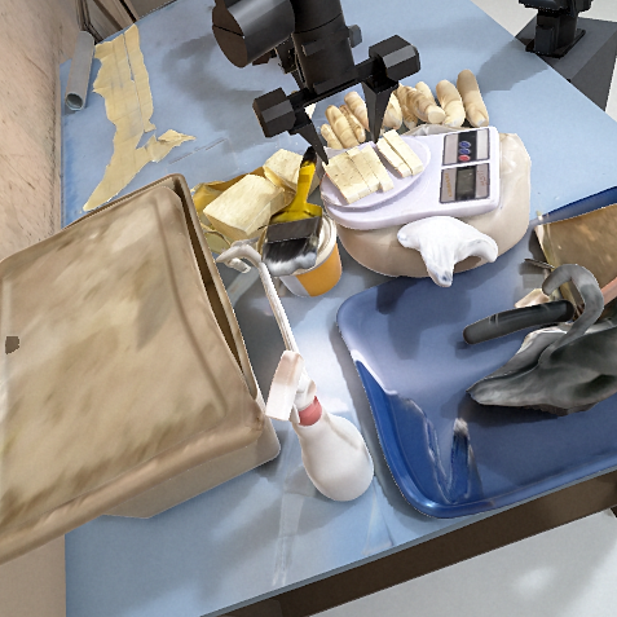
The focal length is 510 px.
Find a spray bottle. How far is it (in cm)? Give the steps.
Pixel: (333, 454)
Edge pixels: (305, 468), (363, 439)
Size in the image = √((363 - 305)² + (468 - 439)²) = 65 px
Actual size ≈ 6.7 cm
Depth = focal length × actual size / size in the image = 510 × 6.7 / 65 = 52.6 cm
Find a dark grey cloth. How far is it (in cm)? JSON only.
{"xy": [554, 379], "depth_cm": 48.1}
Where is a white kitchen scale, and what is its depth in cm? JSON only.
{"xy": [446, 171], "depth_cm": 64.0}
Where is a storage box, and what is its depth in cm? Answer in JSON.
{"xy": [84, 355], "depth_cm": 56.7}
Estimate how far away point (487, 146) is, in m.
0.645
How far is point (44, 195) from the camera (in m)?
1.025
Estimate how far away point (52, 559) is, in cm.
63.3
